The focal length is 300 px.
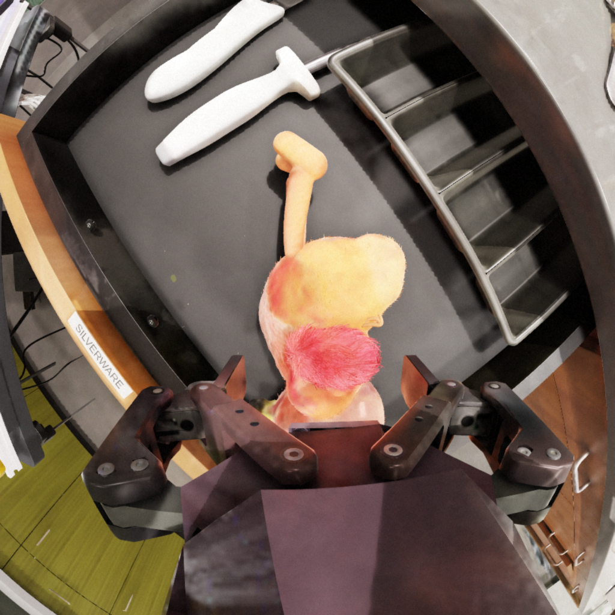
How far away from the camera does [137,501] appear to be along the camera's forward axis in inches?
2.39

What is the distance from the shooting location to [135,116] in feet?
0.661

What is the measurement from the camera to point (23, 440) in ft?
0.752

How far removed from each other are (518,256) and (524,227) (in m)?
0.043

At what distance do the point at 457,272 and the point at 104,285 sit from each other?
10.74 inches

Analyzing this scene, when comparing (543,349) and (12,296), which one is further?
(12,296)

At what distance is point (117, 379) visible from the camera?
0.170m

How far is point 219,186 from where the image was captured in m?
0.217

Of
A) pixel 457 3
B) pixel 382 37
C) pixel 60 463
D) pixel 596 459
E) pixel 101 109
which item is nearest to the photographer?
pixel 457 3

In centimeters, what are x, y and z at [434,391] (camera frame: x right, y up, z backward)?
(4.9, -3.2, -10.7)

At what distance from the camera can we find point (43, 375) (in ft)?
3.685

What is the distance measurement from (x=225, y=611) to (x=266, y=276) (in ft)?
0.718

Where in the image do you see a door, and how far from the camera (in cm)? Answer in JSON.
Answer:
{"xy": [558, 523], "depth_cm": 50.7}

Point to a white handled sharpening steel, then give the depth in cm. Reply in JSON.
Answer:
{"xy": [235, 110], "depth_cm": 18.4}

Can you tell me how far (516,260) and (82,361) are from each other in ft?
4.977

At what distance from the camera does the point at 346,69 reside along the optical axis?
0.171 metres

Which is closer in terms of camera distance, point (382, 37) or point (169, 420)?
point (169, 420)

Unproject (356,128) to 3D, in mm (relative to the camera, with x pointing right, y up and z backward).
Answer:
(38, 140, -207)

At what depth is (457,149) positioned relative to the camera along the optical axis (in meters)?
0.207
